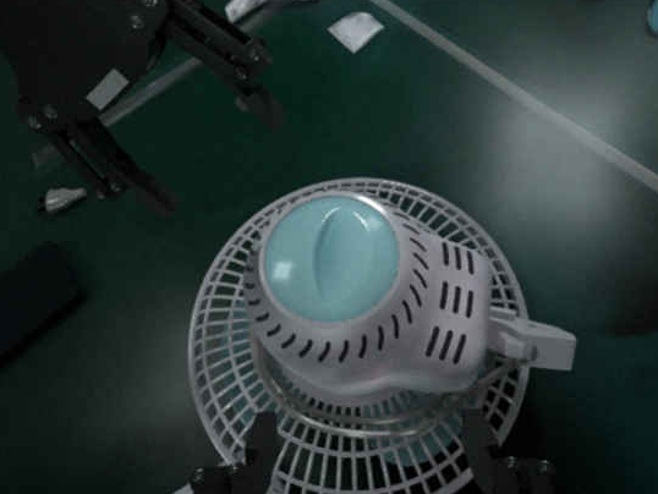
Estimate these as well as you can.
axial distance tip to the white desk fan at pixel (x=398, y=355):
1.6cm.
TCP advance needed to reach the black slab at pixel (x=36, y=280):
23.2cm.
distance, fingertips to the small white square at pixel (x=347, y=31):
40.1cm.
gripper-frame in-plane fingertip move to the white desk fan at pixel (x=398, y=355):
Right: 1.2cm, then up: 2.2cm.
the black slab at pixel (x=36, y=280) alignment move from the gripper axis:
Left: 27.9cm, then down: 2.5cm.
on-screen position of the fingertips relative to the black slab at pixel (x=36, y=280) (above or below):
Below.
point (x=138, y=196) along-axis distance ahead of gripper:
8.5cm.
